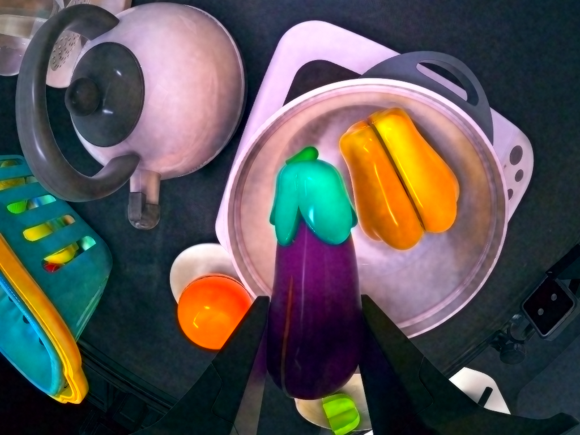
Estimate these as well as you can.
Query: How far would I have to move to get from the kettle lid at (112, 110) to the purple eggplant at (308, 276) in a straight line?
Result: My estimate is 122 mm.
Query: Where along the depth axis is the white kettle at (199, 92), counting from the camera?
Result: It's roughly 139 mm from the lens.
Query: Please tell me the depth of the kettle lid at (112, 110) as seen from the camera.
Result: Depth: 121 mm.
